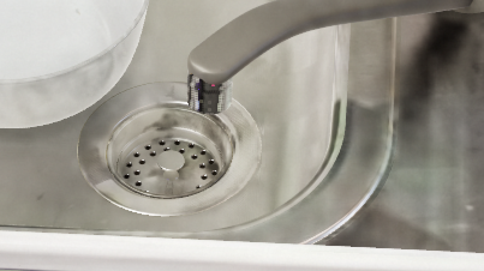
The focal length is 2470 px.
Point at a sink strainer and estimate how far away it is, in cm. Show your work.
Position in the image: (202, 149)
Endpoints: (106, 152), (231, 152)
Apparent size = 231 − 106 = 125 px
Real size ≈ 8.1 cm
Distance from the camera = focal length × real size / apparent size = 2470 × 8.1 / 125 = 160.1 cm
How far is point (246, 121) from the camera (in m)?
1.609
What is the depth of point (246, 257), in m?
1.256
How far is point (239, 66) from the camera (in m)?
1.237
